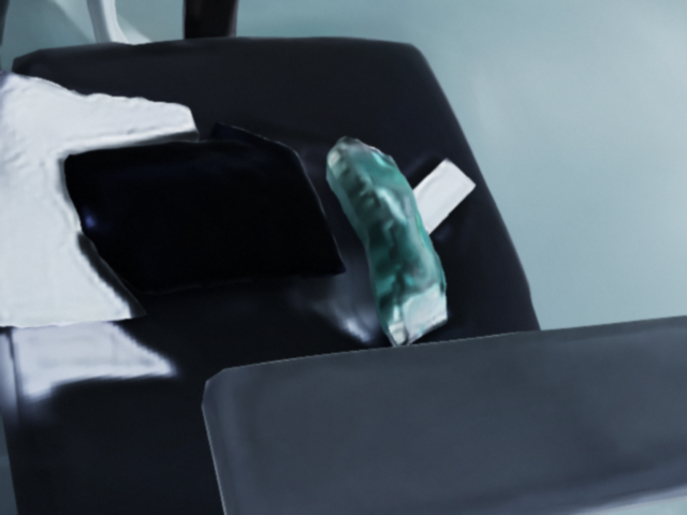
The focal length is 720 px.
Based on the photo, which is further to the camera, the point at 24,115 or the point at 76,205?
the point at 24,115

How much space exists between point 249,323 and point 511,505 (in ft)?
1.177

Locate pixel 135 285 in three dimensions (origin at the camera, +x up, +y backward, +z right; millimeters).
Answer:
(-22, -557, -160)

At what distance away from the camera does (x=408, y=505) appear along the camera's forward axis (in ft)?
0.821

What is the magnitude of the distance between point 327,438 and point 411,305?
0.316 meters

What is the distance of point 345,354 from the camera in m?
0.280

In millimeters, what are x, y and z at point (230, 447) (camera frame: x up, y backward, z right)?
(-68, -259, -41)

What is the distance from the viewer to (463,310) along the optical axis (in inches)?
24.63

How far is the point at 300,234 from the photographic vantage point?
58.8 centimetres

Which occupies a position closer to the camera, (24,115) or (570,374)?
(570,374)

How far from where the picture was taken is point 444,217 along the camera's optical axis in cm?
67.4

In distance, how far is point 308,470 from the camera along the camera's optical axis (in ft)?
0.833

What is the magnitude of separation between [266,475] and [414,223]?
1.223 feet

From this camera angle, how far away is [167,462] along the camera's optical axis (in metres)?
0.518

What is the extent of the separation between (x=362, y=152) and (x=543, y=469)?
0.416 m

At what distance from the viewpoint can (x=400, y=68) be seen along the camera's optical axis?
0.792 meters

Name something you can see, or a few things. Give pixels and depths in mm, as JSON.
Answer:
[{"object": "black cloth", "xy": [185, 192], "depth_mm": 577}, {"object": "green packet", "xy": [403, 296], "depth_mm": 567}, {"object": "small white block", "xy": [430, 202], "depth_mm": 675}]

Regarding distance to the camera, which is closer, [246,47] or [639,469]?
[639,469]
